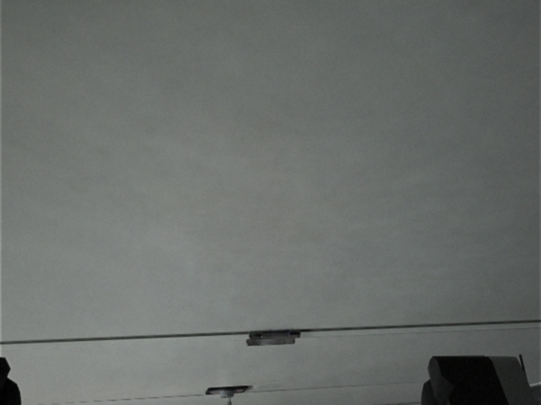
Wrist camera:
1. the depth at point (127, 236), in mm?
~401 millimetres
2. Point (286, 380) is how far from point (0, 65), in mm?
~1076 millimetres
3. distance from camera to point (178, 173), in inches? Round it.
~13 inches
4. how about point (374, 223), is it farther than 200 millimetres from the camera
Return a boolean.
True
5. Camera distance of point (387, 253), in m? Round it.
~0.48 metres
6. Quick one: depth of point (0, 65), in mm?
~225 millimetres
